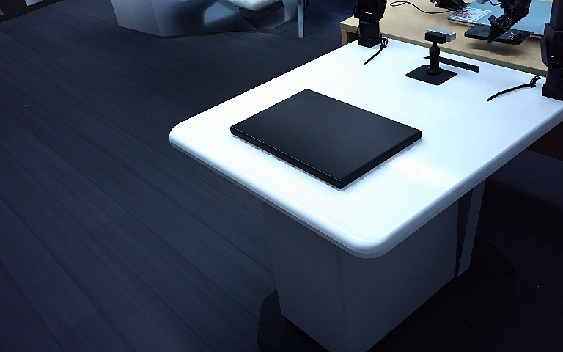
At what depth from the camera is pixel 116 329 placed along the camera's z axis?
2.039 meters

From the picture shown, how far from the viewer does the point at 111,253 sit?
7.824 ft

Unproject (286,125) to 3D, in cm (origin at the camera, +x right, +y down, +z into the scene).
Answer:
(1.1, -11.9, 141.7)

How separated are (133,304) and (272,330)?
24.29 inches

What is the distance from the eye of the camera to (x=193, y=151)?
1.438m

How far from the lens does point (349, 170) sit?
1223 mm

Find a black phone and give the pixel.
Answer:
[520,37]

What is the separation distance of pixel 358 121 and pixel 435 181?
0.275m

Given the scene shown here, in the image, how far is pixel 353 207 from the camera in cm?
115.3

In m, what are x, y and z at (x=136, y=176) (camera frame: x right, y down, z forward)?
(-0.688, 0.002, 2.834)

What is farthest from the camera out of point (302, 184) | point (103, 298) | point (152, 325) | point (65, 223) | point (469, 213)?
point (65, 223)

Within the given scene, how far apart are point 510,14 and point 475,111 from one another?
0.368m

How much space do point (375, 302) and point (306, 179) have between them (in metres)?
0.477

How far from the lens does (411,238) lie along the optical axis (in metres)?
1.556

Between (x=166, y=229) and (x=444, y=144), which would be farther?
(x=166, y=229)

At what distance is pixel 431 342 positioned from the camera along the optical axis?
163.6 cm

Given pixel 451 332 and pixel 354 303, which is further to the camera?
pixel 451 332

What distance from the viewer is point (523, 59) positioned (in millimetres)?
1591

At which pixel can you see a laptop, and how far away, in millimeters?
(308, 137), 1357 millimeters
